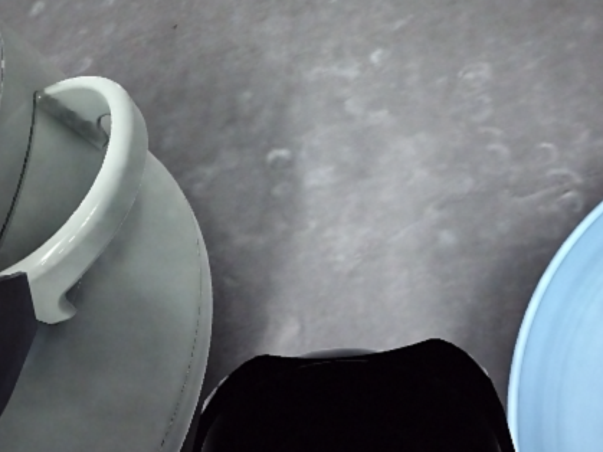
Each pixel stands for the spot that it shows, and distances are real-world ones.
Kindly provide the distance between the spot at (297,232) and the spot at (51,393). 13.5 cm
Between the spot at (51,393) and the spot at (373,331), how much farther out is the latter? 6.9 cm
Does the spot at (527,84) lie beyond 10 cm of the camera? Yep
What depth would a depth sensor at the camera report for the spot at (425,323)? 23.4 cm
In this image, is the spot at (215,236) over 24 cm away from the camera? Yep
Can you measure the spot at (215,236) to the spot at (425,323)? 11.4 cm
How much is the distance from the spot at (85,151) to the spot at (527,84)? 18.5 cm
